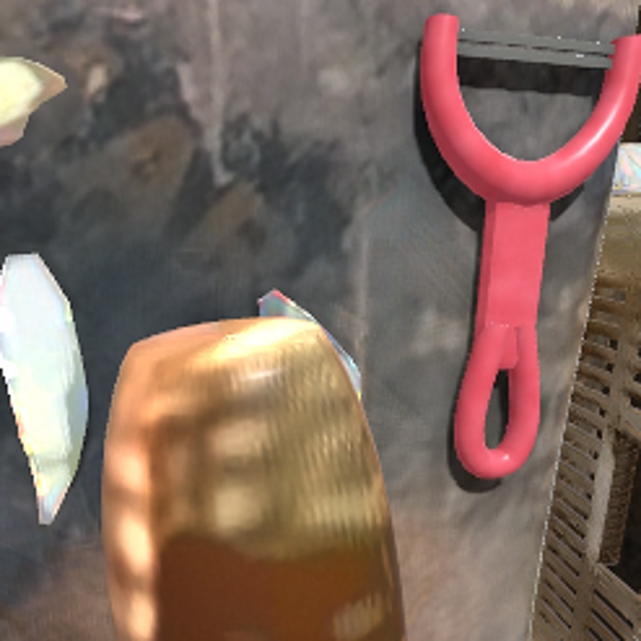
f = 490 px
physical length of the loose peel at (27, 281) = 6.5 centimetres
depth of the loose peel at (27, 281) = 12.6 centimetres
the red handheld peeler at (507, 260) distance from the loose peel at (27, 281) = 13.3 centimetres
the loose peel at (27, 281) aperture needed = 2.0 centimetres
